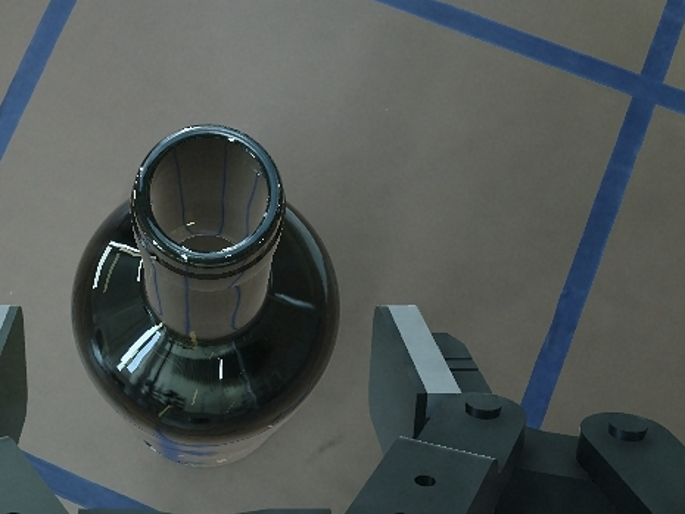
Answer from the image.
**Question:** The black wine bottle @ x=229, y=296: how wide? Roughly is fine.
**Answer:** 0.07 m

